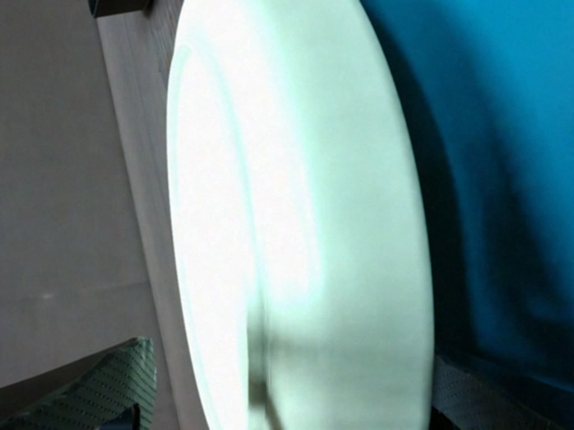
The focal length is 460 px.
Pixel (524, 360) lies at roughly 9 cm from the camera.
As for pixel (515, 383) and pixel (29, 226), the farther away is pixel (29, 226).
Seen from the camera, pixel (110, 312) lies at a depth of 54 cm.
